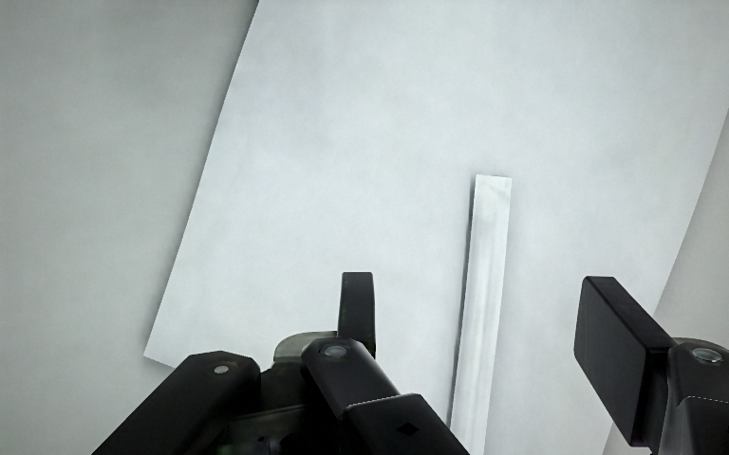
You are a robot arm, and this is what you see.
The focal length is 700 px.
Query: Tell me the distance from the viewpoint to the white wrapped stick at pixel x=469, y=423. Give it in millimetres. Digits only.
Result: 266
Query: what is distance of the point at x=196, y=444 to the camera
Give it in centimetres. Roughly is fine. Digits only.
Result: 10
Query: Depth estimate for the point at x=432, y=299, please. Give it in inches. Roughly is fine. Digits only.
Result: 11
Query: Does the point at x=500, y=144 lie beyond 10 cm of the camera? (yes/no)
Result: yes
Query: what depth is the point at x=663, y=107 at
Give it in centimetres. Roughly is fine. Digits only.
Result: 27
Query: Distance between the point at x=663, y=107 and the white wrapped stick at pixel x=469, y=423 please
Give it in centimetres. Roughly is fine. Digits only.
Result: 14
